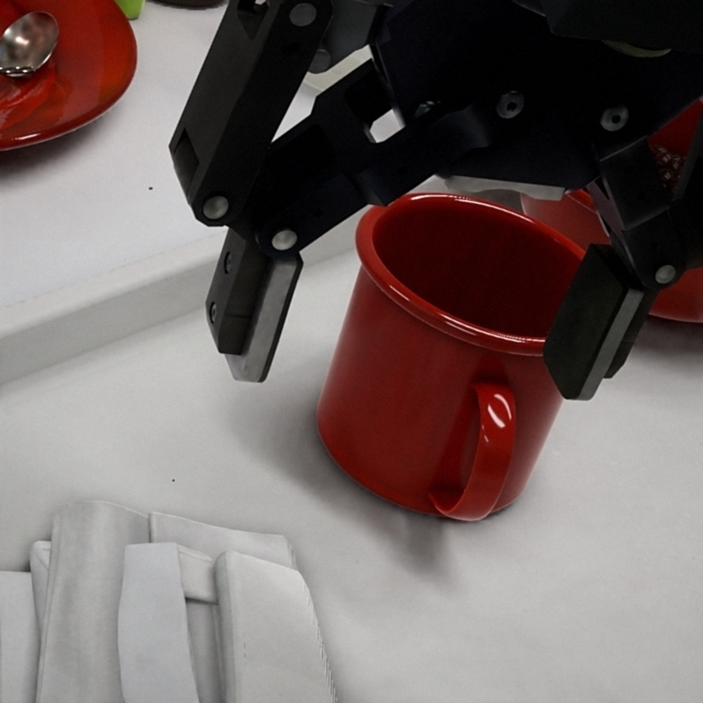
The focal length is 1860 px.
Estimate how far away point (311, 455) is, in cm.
64.7
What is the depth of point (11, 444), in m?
0.607
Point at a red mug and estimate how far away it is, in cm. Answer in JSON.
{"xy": [436, 332], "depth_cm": 59.7}
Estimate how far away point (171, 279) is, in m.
0.675
